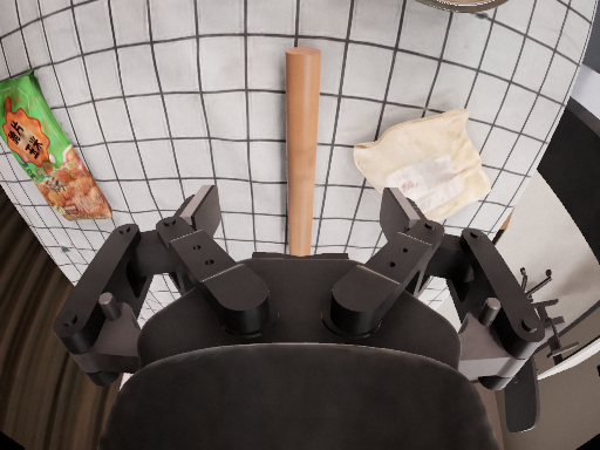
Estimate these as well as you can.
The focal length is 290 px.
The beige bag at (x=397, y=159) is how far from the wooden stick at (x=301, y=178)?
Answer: Roughly 3.3 inches
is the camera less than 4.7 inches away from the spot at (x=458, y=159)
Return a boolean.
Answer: False
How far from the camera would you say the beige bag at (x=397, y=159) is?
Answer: Roughly 9.2 inches
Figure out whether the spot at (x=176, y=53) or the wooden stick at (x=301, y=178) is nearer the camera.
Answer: The spot at (x=176, y=53)
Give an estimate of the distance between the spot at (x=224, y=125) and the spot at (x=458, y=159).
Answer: Roughly 8.4 inches
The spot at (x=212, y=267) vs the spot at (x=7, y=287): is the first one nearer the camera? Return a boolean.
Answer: True
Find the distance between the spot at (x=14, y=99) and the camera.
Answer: Roughly 6.9 inches
